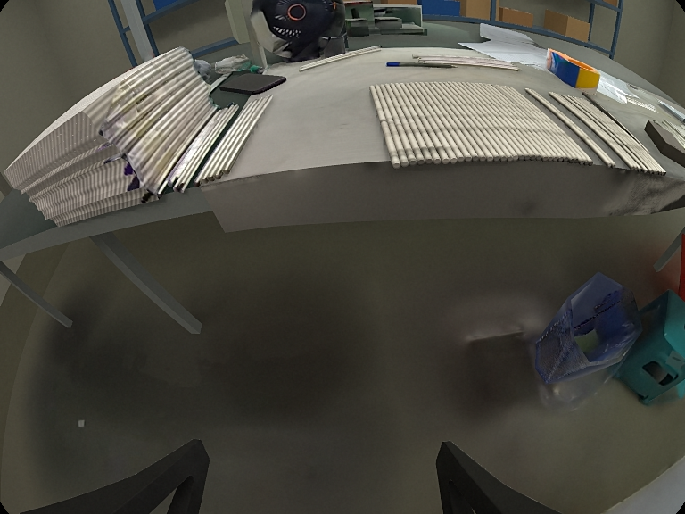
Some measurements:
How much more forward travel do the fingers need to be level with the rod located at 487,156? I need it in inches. 7.8 inches.
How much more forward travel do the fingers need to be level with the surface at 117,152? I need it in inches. 6.9 inches.
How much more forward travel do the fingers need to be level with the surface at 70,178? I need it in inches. 7.2 inches.
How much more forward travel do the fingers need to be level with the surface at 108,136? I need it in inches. 6.3 inches.
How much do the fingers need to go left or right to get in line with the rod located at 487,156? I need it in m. 0.151 meters right.
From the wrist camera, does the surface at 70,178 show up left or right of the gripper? Left.
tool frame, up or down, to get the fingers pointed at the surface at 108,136 Up.
